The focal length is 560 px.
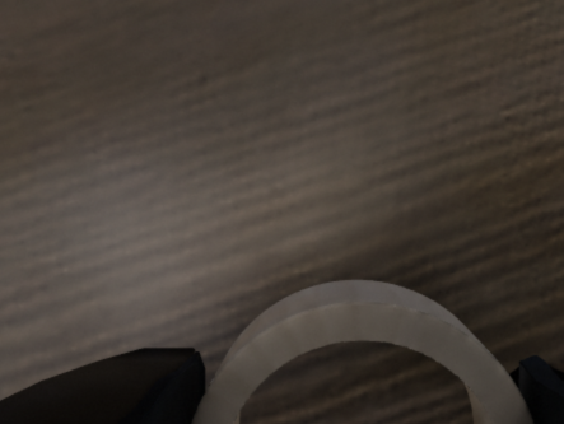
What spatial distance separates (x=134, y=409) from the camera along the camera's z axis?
0.053 meters

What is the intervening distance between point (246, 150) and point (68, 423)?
0.070 metres

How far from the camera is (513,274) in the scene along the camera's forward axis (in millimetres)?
109

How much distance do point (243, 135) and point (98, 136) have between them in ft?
0.095

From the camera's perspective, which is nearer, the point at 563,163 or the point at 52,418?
the point at 52,418

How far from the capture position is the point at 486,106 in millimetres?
110

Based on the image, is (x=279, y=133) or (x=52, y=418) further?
(x=279, y=133)

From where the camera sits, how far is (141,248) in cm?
11.4

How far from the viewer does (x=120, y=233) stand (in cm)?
11.4

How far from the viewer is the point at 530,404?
6.6cm

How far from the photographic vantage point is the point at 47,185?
11.5 cm

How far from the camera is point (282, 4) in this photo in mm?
113

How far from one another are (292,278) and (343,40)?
0.162 ft

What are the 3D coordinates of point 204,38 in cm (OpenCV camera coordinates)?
(-1.6, -3.5, 11.4)

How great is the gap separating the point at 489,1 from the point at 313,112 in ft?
0.141

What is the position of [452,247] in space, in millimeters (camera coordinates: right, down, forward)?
(34, 7, 109)

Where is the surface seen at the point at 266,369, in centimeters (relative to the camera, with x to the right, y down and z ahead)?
(-0.2, 1.8, 6.5)

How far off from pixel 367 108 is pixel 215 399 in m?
0.067

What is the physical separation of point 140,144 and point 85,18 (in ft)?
0.093

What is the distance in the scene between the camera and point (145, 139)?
0.374ft
